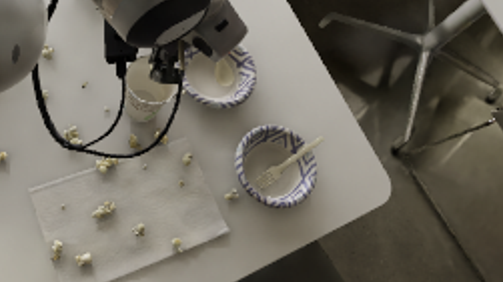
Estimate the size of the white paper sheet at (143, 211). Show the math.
Physical size ≈ 28.1 cm
Edge pixels: (46, 244), (210, 190)
Size in the image = √((210 - 46)² + (244 - 190)²) = 173 px
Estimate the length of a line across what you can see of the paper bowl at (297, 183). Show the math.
Physical size ≈ 14.8 cm
Edge pixels: (275, 126), (275, 208)
Size in the image = 208 - 126 = 82 px
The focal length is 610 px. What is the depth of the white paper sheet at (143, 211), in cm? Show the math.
Distance from the camera = focal length × physical size / size in the image = 610 × 28.1 / 173 = 99.1 cm
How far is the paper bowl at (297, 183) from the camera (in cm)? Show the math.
Distance from the camera = focal length × physical size / size in the image = 610 × 14.8 / 82 = 110.1 cm
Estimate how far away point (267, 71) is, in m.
1.170
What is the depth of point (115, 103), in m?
1.056
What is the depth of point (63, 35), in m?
1.080
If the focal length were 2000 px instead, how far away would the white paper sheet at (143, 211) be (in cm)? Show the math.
Distance from the camera = focal length × physical size / size in the image = 2000 × 28.1 / 173 = 324.9 cm
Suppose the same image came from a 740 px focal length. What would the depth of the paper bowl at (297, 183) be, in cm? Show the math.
Distance from the camera = focal length × physical size / size in the image = 740 × 14.8 / 82 = 133.6 cm
